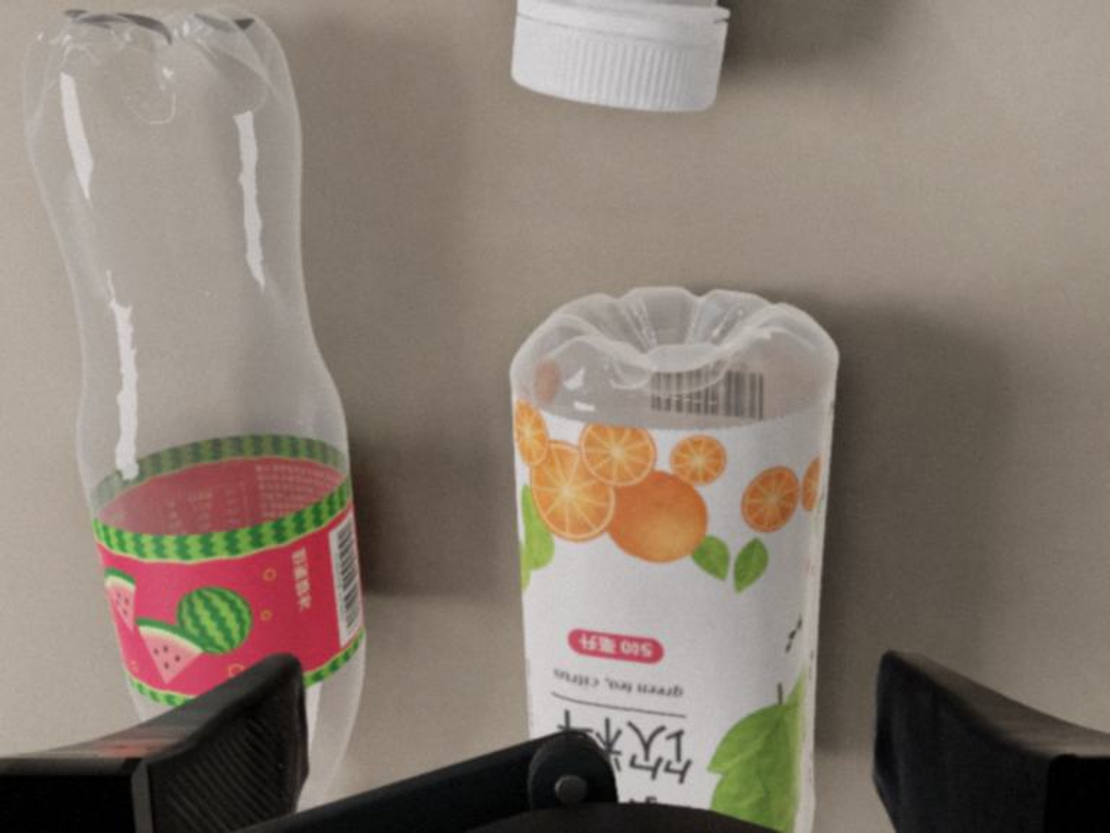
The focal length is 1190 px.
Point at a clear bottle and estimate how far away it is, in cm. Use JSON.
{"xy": [179, 394], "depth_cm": 26.0}
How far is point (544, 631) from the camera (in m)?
0.248
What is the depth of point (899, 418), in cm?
26.9
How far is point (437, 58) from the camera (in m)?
0.276
